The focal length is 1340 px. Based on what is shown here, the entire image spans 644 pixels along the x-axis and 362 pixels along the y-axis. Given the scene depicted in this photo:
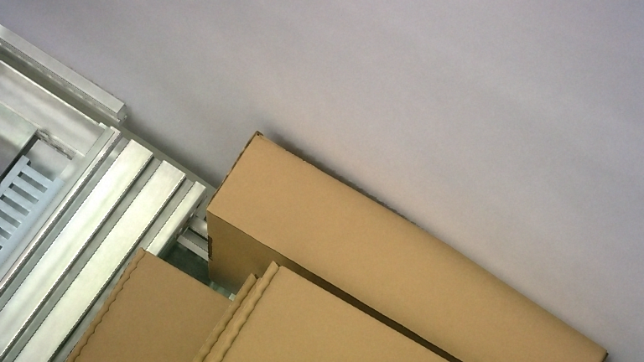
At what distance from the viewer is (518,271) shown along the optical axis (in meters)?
0.802

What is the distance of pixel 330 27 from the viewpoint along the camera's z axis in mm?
675

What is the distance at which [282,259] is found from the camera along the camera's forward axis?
84.4cm

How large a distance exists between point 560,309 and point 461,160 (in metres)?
0.152

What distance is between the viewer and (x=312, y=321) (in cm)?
80.3

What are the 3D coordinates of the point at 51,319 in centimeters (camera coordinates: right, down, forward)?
(-19.7, 10.1, 97.8)

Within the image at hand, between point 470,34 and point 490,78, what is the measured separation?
3.1 cm

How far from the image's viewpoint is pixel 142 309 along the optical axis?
92.3 cm

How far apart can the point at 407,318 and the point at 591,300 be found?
0.116 meters

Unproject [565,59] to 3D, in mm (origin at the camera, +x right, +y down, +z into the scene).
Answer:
(101, -51, 557)

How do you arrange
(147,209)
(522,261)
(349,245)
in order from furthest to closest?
(147,209), (349,245), (522,261)

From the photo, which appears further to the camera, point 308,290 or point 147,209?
point 147,209

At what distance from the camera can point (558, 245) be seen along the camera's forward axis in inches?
28.77

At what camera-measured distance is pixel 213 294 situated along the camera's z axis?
0.929 m

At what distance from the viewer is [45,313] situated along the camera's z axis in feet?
3.243

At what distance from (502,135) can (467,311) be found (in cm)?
20.0

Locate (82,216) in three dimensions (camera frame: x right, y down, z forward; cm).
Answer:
(-17.9, 2.7, 100.4)

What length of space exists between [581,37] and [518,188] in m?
0.175

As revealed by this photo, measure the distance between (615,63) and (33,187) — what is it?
579mm

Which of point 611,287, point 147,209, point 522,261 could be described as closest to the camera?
point 611,287

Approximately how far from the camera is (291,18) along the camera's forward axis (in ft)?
2.287

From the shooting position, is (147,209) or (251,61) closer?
(251,61)

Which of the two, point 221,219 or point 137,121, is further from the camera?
point 137,121
